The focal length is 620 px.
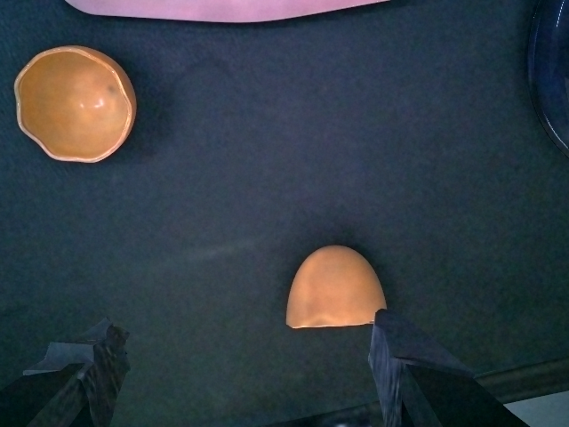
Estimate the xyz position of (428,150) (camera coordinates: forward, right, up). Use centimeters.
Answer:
(26.4, 6.1, 2.7)

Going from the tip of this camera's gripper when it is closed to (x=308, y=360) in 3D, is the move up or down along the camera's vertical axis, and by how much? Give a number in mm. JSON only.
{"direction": "down", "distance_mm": 42}

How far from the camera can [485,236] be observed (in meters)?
0.279

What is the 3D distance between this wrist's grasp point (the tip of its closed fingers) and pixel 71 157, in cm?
11.5

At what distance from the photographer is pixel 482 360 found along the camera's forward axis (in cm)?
30.5

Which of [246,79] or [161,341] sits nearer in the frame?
[246,79]

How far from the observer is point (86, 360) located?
0.460 ft

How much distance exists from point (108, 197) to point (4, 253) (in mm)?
58

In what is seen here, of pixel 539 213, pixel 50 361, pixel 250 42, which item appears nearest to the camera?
pixel 50 361

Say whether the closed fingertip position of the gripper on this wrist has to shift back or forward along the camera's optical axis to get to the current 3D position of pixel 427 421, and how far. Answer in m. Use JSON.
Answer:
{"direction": "back", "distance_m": 0.045}

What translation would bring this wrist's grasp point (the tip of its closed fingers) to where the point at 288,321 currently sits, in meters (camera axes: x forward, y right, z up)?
(0.097, 0.011, -0.015)

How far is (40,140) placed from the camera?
236 millimetres

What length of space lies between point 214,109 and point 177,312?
101mm

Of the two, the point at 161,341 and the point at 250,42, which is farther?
the point at 161,341

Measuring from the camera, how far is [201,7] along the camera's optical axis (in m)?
0.231

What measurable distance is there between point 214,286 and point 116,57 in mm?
111

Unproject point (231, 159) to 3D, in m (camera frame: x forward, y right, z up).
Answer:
(0.267, -0.023, 0.023)

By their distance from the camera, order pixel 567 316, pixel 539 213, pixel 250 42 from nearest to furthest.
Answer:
pixel 250 42
pixel 539 213
pixel 567 316

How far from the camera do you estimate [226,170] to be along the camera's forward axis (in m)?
0.269

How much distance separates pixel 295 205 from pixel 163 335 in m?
0.094

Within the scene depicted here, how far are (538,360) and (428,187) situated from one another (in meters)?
0.108

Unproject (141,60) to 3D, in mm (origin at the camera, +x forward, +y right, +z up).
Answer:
(251, -58, 61)

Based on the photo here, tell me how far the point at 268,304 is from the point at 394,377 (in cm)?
16.0

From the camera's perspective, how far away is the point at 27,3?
0.797 ft

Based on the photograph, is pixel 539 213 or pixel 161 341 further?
pixel 161 341

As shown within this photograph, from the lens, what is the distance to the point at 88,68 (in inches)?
9.76

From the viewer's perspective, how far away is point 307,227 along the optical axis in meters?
0.279
